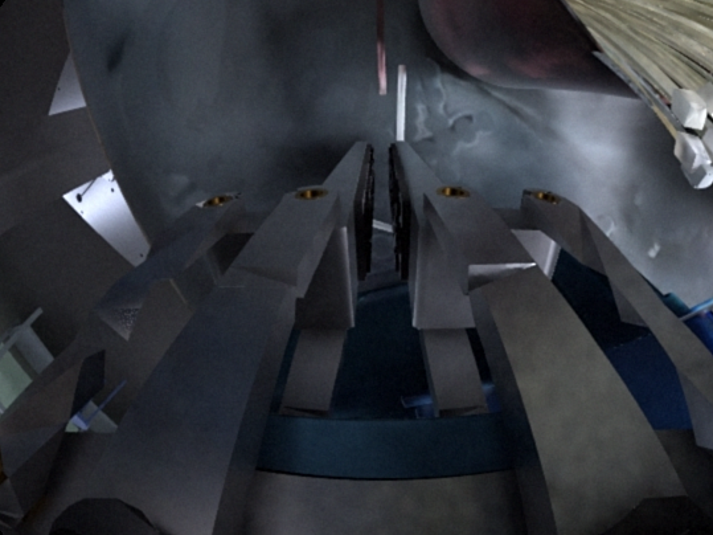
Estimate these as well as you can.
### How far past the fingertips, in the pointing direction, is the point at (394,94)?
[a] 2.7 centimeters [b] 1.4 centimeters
a

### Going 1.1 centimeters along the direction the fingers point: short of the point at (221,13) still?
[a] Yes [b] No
a

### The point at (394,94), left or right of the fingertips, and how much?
0.6 centimeters to the right

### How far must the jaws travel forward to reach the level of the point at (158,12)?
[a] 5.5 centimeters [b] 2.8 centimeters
b

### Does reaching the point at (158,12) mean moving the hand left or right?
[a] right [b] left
b

